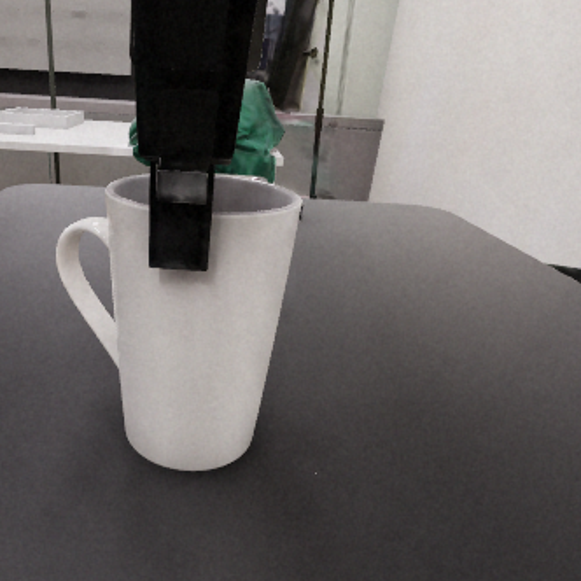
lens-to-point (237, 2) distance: 10.9 centimetres
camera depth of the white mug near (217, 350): 21.1 centimetres
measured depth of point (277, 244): 20.8 centimetres
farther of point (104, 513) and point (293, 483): point (293, 483)
